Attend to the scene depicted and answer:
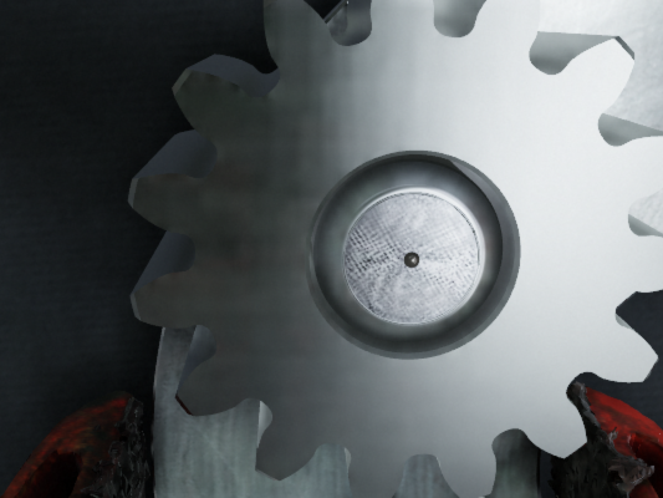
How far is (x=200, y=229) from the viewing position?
0.062 m

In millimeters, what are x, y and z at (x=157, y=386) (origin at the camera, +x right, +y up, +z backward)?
(-19, -15, -92)

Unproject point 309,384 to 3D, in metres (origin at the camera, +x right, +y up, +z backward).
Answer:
(-0.002, -0.010, -0.066)

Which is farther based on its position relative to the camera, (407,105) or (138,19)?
(138,19)

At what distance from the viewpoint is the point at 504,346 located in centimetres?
6.6

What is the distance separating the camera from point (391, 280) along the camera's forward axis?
0.210 ft

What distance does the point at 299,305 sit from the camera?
0.210 ft

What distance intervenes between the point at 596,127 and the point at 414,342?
0.069 ft

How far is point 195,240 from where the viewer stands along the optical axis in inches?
2.46

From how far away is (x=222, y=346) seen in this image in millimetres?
65

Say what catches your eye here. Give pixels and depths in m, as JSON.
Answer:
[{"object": "silver gear", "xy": [300, 364], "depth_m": 0.065}]

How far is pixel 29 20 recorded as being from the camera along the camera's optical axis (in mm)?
100

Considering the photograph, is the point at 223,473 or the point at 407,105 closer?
the point at 407,105

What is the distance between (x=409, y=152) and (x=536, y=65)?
1.4cm

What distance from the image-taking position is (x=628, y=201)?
0.208 ft

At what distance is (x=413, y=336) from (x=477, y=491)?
1.4 centimetres

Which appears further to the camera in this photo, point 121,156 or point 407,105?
point 121,156

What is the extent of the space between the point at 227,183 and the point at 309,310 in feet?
0.037
